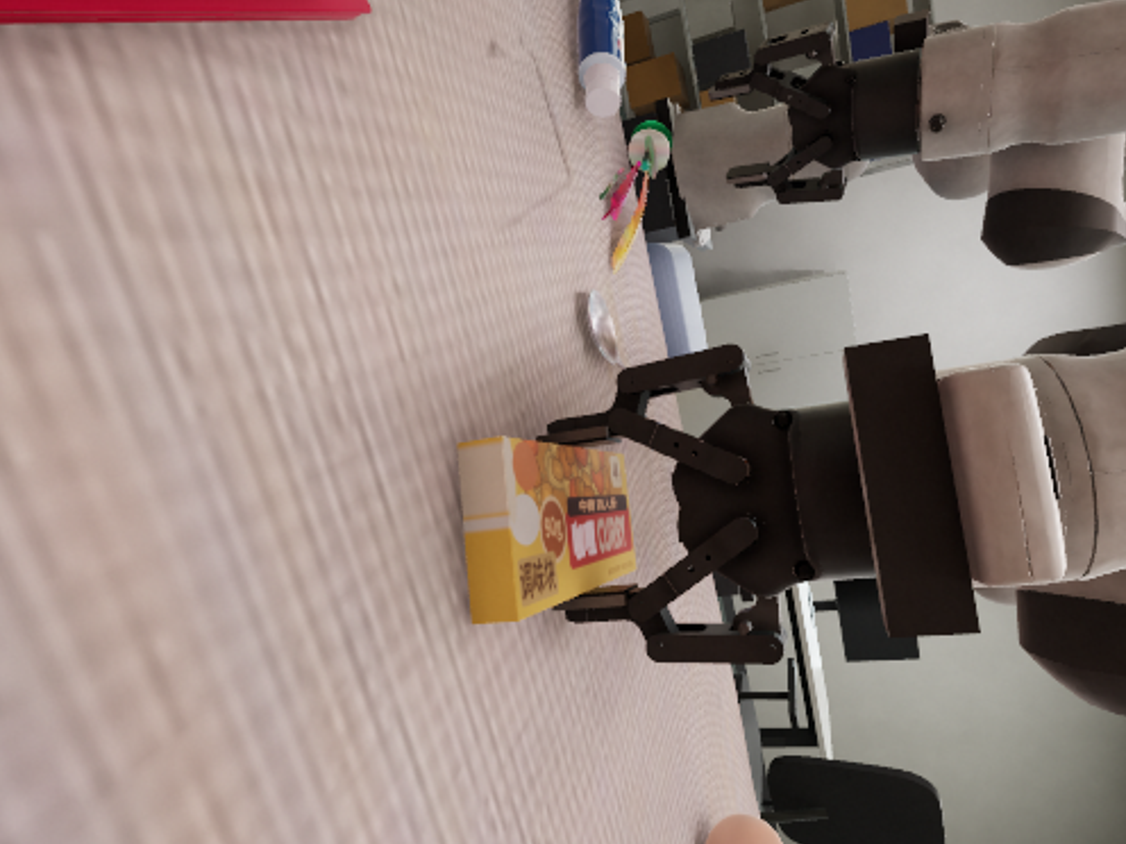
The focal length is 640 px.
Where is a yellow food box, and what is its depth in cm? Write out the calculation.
Pixel: (530, 543)
Edges: (540, 442), (554, 605)
Span in the image = sqrt((554 - 540)**2 + (605 - 442)**2) = 164 px
Physical span ~ 6.8 cm
Distance = focal length * physical span / span in the image = 640 * 6.8 / 164 = 26.5 cm
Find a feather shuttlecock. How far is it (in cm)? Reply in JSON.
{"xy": [648, 137], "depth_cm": 58.2}
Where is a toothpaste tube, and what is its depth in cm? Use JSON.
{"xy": [604, 21], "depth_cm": 47.6}
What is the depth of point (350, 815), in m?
0.17
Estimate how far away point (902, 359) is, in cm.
19.8
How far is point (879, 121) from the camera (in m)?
0.49
